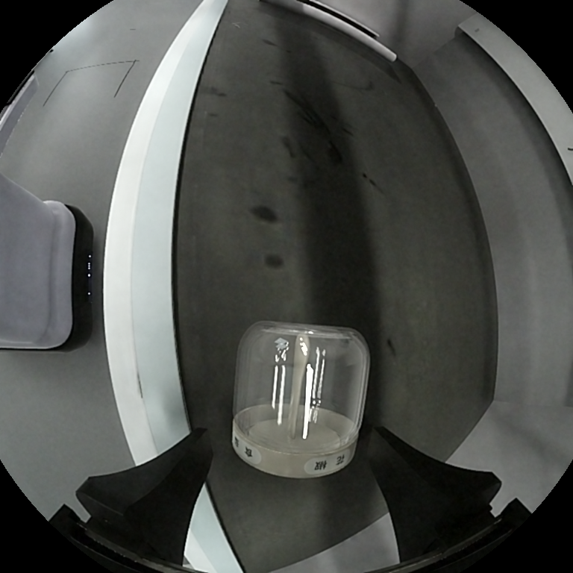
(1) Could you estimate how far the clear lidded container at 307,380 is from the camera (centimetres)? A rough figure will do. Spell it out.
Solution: ten centimetres
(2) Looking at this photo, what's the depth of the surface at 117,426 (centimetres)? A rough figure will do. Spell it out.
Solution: seventy centimetres
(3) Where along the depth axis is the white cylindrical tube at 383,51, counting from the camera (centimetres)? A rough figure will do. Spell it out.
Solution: thirty-seven centimetres
